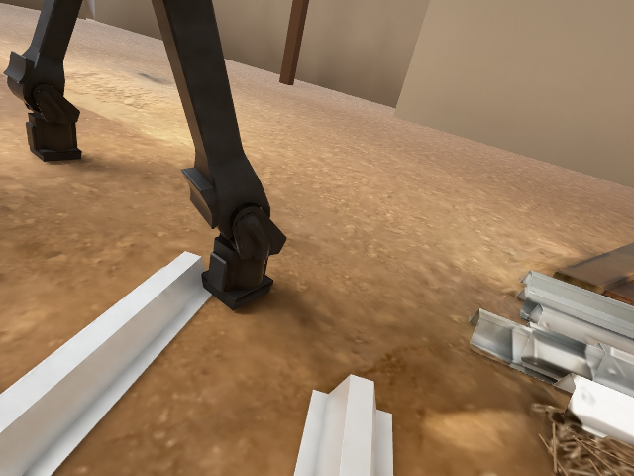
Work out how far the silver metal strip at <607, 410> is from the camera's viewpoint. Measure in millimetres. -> 365 millimeters
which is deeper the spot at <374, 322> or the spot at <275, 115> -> the spot at <275, 115>
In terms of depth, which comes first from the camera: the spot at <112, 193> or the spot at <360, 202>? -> the spot at <112, 193>
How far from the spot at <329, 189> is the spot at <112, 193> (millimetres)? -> 458 millimeters
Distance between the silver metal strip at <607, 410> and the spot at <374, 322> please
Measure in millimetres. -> 250 millimeters
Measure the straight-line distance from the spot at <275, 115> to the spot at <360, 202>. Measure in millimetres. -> 917 millimeters
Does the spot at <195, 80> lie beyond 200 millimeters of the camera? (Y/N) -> Y
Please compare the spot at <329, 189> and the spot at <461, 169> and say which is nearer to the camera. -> the spot at <329, 189>
